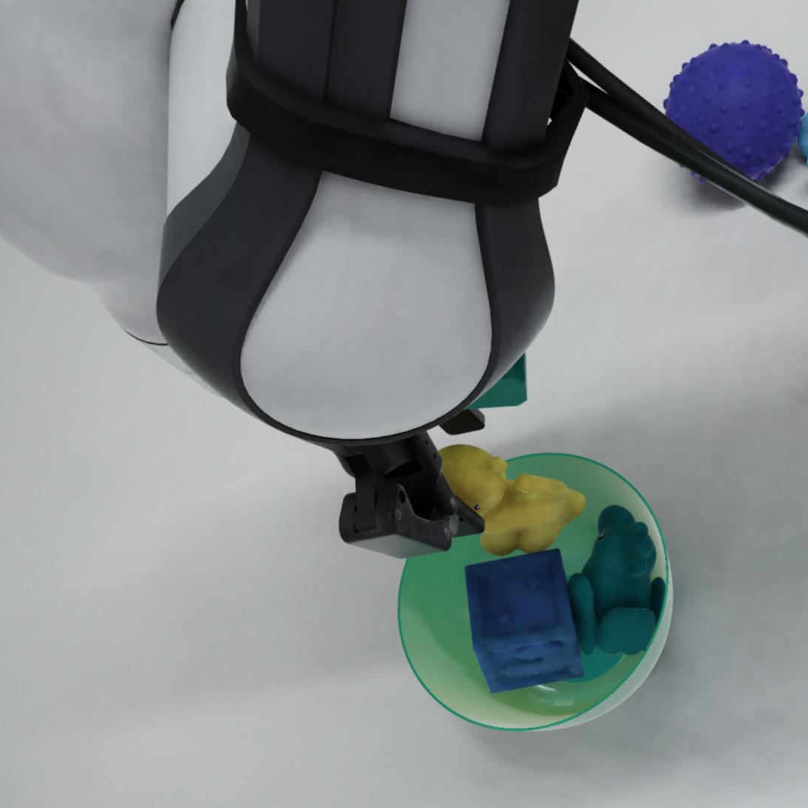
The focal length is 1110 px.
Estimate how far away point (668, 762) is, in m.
0.60
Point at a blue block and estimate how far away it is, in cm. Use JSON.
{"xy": [544, 634], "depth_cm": 58.0}
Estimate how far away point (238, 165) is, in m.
0.23
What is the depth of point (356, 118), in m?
0.21
